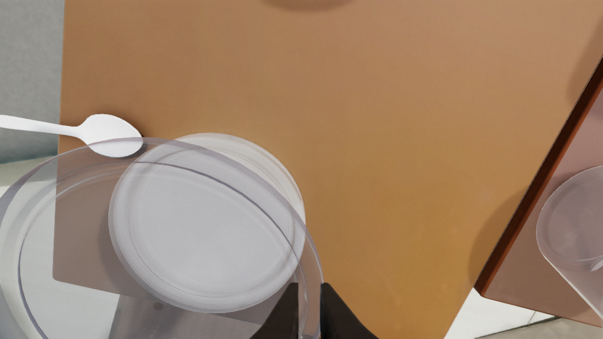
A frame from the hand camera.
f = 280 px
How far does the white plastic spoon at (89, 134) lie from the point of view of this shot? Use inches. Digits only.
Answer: 6.6
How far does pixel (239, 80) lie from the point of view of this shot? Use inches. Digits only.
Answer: 6.4
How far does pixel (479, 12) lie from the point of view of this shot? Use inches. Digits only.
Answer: 6.1
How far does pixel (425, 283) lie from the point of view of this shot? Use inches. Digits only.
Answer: 8.1
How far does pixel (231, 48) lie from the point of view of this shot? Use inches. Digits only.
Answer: 6.2
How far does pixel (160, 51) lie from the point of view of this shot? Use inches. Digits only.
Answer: 6.2
